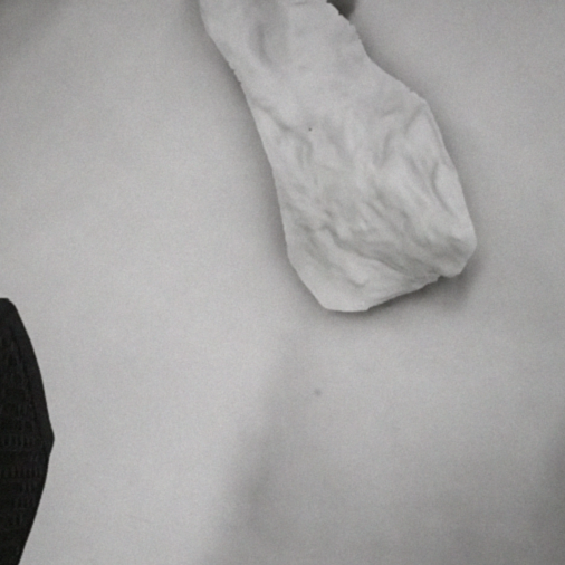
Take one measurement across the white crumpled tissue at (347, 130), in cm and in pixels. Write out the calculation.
True span ≈ 4.0 cm
Edge pixels: (269, 159), (427, 102)
Span in pixels = sqrt((427 - 269)^2 + (159 - 102)^2) = 168 px
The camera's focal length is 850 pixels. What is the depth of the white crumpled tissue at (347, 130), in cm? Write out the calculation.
Distance = focal length * true span / span in pixels = 850 * 4.0 / 168 = 20.2 cm
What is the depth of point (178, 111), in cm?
20.9
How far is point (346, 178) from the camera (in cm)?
18.9
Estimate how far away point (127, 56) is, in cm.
20.7
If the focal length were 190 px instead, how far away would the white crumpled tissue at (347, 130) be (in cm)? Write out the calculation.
Distance = focal length * true span / span in pixels = 190 * 4.0 / 168 = 4.5 cm
